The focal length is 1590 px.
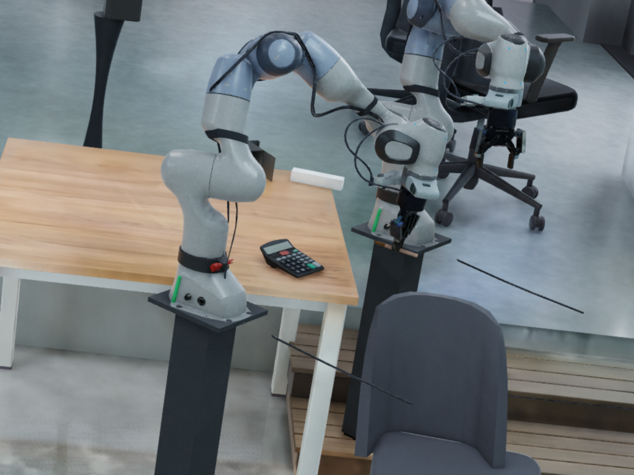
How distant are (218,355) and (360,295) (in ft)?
5.264

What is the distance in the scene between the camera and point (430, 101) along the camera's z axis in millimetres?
4537

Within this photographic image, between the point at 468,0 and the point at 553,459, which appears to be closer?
the point at 468,0

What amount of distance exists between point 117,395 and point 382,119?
1.567 metres

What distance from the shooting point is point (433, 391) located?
410.1cm

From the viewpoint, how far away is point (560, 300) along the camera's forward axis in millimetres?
5769

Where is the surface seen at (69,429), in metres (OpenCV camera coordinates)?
(-0.758, 0.587, 4.870)

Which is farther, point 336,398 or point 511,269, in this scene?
point 511,269

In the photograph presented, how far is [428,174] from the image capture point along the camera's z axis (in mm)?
4028

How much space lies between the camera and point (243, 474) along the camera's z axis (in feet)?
15.656

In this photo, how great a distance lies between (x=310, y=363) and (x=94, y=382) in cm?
71.6

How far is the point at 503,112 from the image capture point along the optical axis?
4.084 metres

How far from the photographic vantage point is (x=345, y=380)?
5075 mm

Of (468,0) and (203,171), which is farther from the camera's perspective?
(468,0)

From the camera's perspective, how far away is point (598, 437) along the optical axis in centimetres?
514.1

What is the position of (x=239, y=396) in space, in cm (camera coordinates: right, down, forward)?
(-25.7, 52.4, 526.4)

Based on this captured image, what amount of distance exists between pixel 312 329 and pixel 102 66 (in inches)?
49.35
